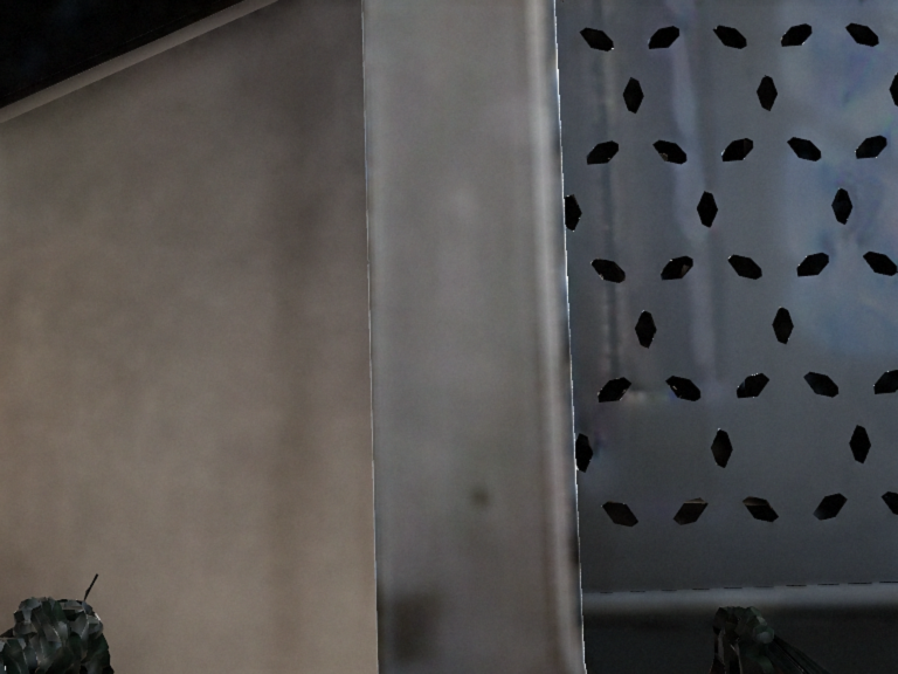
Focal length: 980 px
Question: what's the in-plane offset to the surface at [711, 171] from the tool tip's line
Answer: Right: 2.3 inches; up: 0.5 inches

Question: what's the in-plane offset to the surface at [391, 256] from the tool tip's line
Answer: Left: 0.1 inches; up: 1.0 inches

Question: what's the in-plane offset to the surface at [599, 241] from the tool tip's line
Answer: Right: 1.4 inches; up: 0.0 inches

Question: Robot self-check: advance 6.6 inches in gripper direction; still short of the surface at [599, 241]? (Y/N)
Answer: N

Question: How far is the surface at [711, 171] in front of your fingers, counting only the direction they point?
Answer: Approx. 4.6 inches

